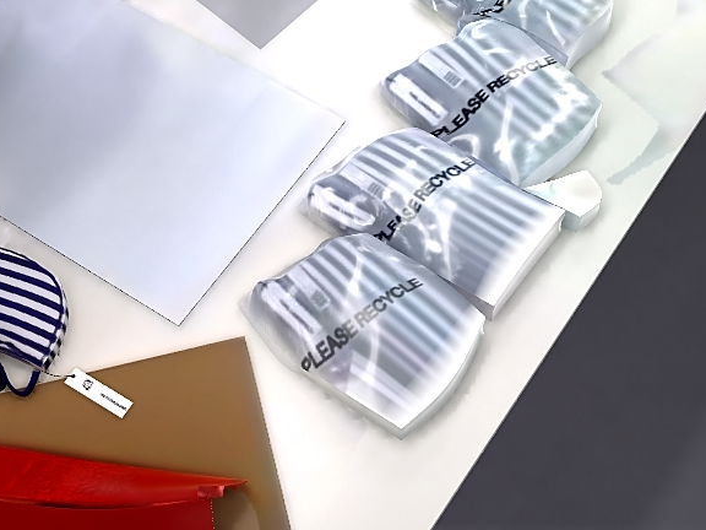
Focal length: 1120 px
Estimate the distance from the camera to the brown cardboard sheet located at (216, 403). Round it.
=> 172 centimetres
If you stretched a string from the bagged striped pouch located at (441, 185) straight to the brown cardboard sheet located at (216, 403), how long would it be? Round it.
=> 50 centimetres
Depth reading at the bagged striped pouch located at (441, 185)? Round it.
=> 180 centimetres
What distance separates the spot at pixel (439, 195) from the camera? Round it.
=> 179 centimetres
What's the depth to the spot at pixel (483, 221)? Round it.
=> 177 centimetres
